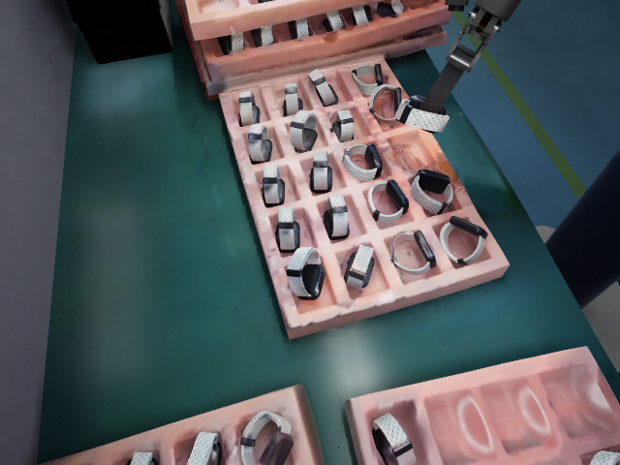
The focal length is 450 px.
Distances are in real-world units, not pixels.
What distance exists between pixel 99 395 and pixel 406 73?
2.516ft

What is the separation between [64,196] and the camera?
76.1 cm

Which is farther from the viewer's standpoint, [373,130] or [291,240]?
[373,130]

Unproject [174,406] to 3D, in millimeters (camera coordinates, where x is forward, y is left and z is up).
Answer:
(572, 171, -220)

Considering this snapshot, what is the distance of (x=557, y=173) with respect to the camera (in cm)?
167.6

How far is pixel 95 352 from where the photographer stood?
61.4 cm

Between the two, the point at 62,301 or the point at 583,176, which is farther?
the point at 583,176

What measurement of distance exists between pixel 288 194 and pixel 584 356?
461mm

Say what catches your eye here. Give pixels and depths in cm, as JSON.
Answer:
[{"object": "watch", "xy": [279, 452], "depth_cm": 49.6}]

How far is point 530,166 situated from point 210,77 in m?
1.339

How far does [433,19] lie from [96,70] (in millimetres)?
681

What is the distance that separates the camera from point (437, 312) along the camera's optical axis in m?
0.626

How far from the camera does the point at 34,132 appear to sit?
71.5cm

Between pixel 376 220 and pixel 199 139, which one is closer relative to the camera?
pixel 376 220

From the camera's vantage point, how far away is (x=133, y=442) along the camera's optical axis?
1.715ft

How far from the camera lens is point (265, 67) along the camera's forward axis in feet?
2.654

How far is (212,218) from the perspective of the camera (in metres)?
0.725

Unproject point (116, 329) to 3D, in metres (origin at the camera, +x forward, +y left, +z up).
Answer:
(0.630, 0.269, -0.136)
